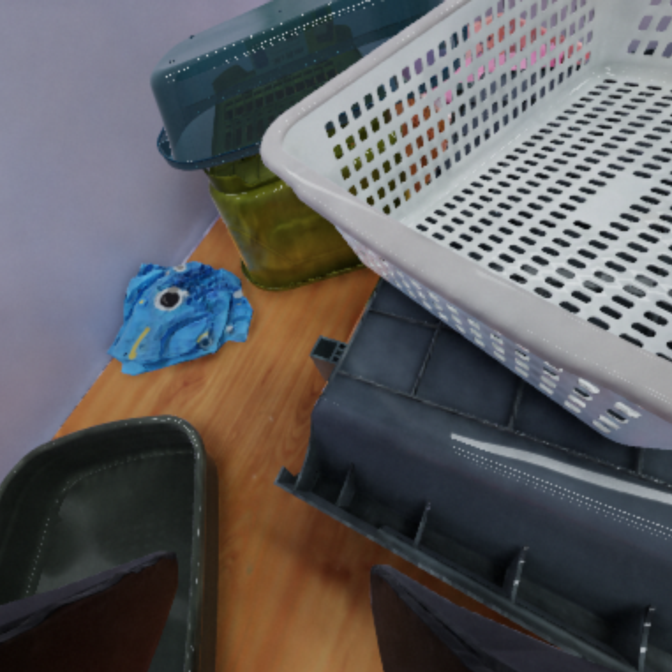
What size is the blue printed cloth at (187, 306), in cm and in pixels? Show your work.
True size ≈ 19.1 cm
Edge pixels: (123, 324), (241, 292)
Size in pixels = √((241 - 123)² + (324 - 292)²) = 122 px
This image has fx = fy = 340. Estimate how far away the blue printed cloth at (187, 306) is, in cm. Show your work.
Distance = focal length · true size / size in pixels = 340 · 19.1 / 122 = 53.2 cm
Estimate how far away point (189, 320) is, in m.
0.491
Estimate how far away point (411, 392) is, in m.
0.197
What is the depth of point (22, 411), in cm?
46.5
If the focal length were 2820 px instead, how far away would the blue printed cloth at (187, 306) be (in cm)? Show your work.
Distance = focal length · true size / size in pixels = 2820 · 19.1 / 122 = 441.5 cm
